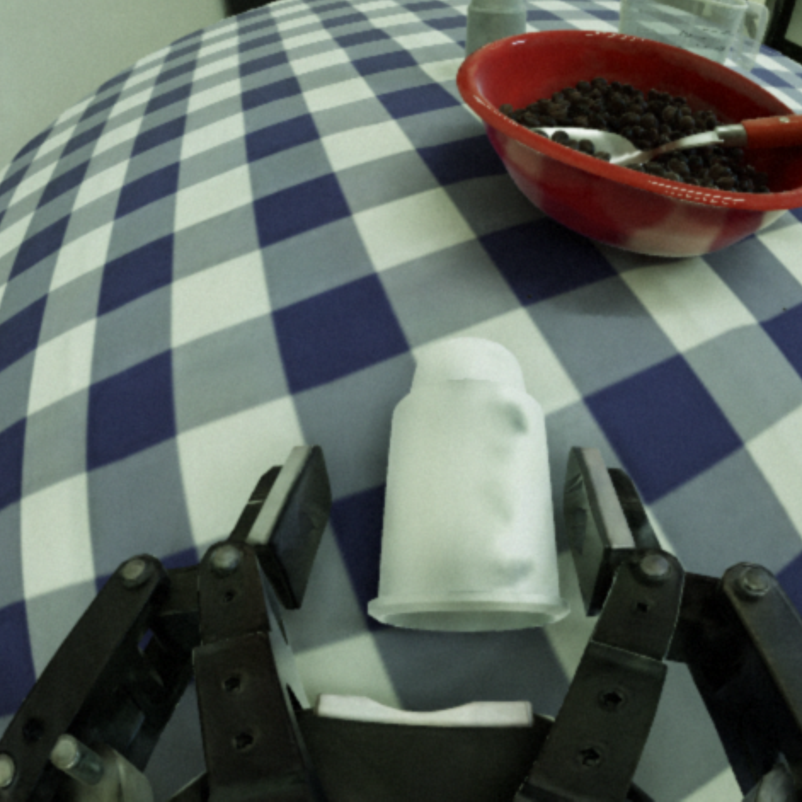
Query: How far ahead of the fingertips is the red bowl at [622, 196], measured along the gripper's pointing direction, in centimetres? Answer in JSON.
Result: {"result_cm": 5.0}
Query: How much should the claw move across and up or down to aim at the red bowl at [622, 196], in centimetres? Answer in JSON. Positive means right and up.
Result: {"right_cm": 5.4, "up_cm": 6.4}
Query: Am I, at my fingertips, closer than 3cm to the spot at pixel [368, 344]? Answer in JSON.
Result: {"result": false}
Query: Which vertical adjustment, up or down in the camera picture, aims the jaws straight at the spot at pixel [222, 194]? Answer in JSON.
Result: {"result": "up"}
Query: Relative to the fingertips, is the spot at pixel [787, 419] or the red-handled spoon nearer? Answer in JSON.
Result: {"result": "spot at pixel [787, 419]"}
